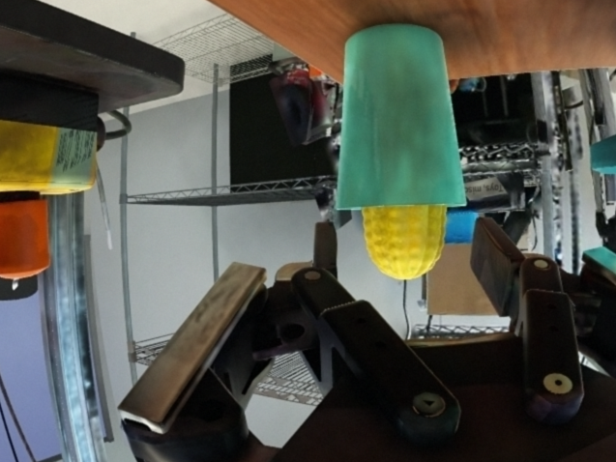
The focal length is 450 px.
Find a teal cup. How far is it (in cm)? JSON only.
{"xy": [397, 77], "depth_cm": 14.9}
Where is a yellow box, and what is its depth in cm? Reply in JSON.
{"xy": [31, 130], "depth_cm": 18.7}
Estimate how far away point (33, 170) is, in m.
0.188
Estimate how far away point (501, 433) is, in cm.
6.9
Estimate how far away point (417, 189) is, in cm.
14.4
